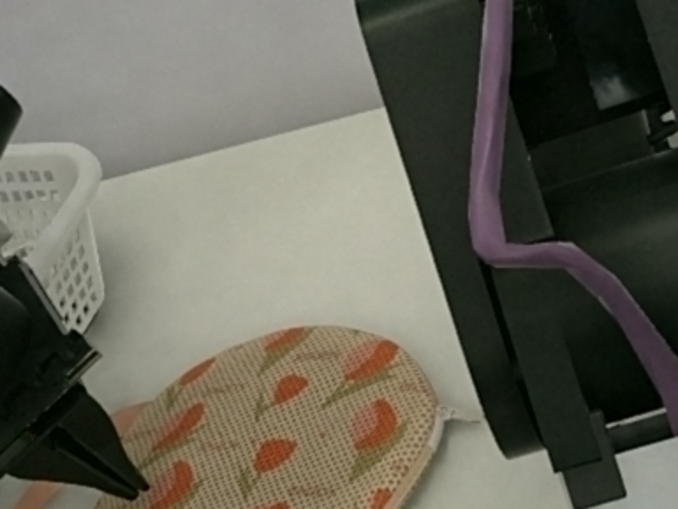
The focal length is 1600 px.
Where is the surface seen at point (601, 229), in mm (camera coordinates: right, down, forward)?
(63, -6, 383)

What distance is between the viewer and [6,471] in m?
0.74

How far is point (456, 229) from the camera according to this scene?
383mm

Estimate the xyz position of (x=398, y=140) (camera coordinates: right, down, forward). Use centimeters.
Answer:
(1.4, -2.8, 38.4)

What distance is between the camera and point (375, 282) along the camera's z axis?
3.142 ft

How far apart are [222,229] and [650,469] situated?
0.69 meters

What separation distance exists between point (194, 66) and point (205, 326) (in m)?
0.20

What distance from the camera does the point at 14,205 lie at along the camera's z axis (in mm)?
1024

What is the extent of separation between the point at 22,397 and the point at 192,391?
0.557ft

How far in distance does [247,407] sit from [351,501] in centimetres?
9.6

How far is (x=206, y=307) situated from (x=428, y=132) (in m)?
0.62

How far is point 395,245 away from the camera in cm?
97.8

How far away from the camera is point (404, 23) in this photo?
383 mm

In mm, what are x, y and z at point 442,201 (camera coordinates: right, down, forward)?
(25, -13, 383)

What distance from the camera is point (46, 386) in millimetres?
733

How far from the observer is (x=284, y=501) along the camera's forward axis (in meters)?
0.80

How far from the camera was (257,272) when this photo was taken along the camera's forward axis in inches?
39.51
